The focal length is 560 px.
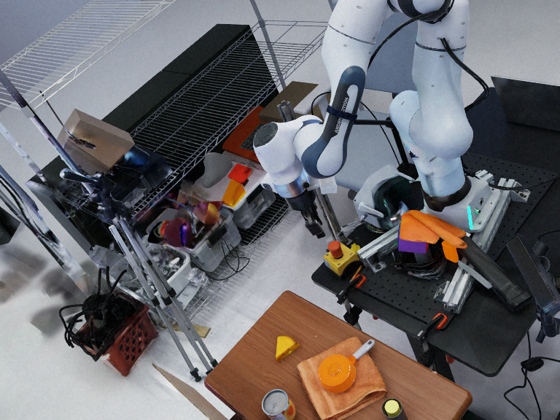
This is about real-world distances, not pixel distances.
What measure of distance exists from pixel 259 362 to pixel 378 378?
33.2 centimetres

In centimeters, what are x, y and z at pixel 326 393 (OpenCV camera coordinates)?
(10.8, 42.7, 131.2)

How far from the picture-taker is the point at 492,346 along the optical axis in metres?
1.324

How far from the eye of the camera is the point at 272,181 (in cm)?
136.4

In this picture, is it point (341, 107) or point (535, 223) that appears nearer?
point (341, 107)

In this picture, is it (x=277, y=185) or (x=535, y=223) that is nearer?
(x=277, y=185)

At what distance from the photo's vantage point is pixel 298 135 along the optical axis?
129.5 centimetres

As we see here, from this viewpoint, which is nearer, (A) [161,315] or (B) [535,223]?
(B) [535,223]

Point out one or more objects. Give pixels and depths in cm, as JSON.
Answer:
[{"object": "cardboard sheet", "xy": [208, 413], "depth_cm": 128.1}, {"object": "laptop", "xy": [515, 98], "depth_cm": 173.7}, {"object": "cable basket", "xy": [112, 329], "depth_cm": 250.9}, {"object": "orange folded towel", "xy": [330, 406], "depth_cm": 128.8}, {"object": "white curved shell", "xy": [387, 180], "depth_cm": 169.7}]

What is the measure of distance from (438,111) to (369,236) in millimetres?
556

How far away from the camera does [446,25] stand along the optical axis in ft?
3.890

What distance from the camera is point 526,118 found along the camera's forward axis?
1.792m

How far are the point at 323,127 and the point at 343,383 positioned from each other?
0.582m

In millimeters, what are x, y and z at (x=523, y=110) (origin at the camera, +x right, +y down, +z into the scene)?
(762, -312, 1767)

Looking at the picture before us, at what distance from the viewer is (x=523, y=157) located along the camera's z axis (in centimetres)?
172.6

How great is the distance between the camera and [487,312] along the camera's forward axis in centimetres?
139.2

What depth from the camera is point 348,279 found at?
1630 millimetres

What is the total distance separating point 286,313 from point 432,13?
33.83 inches
